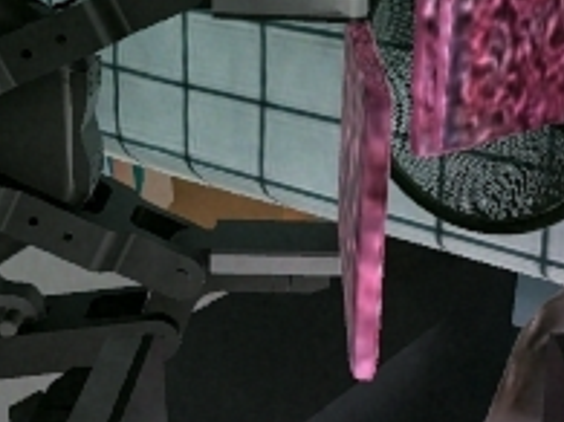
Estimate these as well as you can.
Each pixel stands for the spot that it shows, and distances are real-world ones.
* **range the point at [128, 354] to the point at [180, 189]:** 49.0 inches
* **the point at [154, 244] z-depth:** 10.6 inches
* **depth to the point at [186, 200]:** 54.6 inches
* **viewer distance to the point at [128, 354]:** 5.8 inches
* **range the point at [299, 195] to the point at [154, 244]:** 8.6 inches
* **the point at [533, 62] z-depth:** 13.1 inches
